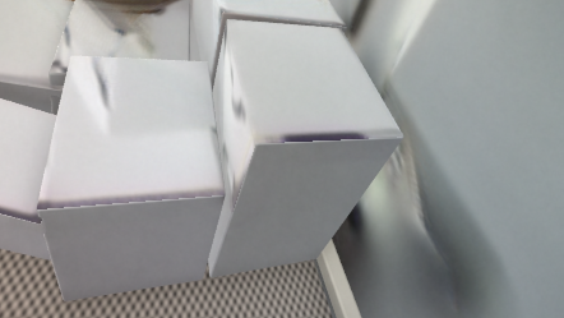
[request] Roughly how far is the surface at (27, 7) from the surface at (195, 235) in the actual scene?
[reply] about 15.1 centimeters
[request] does the camera sit more than 40 centimeters from the surface at (27, 7)
(Y/N)
[reply] N
[request] Measure how far the surface at (141, 90) and the surface at (286, 303) are from each other.
[reply] about 13.4 centimeters
